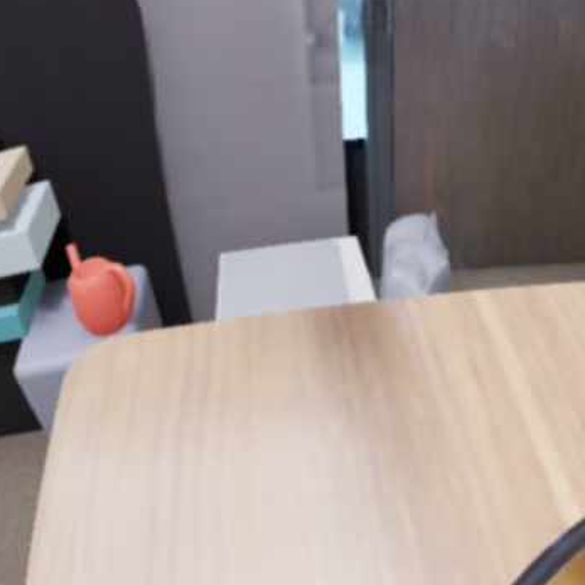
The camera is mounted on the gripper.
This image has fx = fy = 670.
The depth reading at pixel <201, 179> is 146.1 centimeters.
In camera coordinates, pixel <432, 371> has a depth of 29.9 centimeters.
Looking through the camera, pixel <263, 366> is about 31.4 centimeters away.
